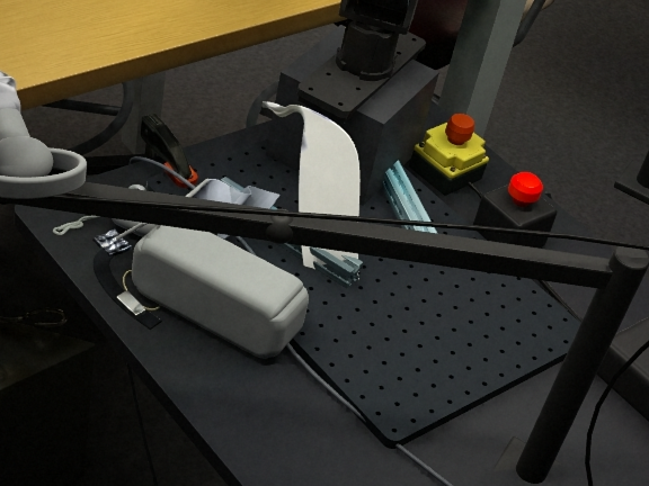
the spot at (x=254, y=314) camera range: 1.31 meters
depth of the spot at (x=159, y=144): 1.54 meters
more remote of the light grey rounded block at (x=219, y=272) and the emergency stop button at (x=435, y=160): the emergency stop button
distance between the spot at (x=159, y=144) and the light grey rounded block at (x=219, y=272): 0.27 meters
deeper object, the spot at (x=647, y=459) vs the spot at (x=249, y=87): the spot at (x=249, y=87)
range to the spot at (x=326, y=127): 1.38 meters
lens-to-spot at (x=254, y=222) distance: 1.08 meters
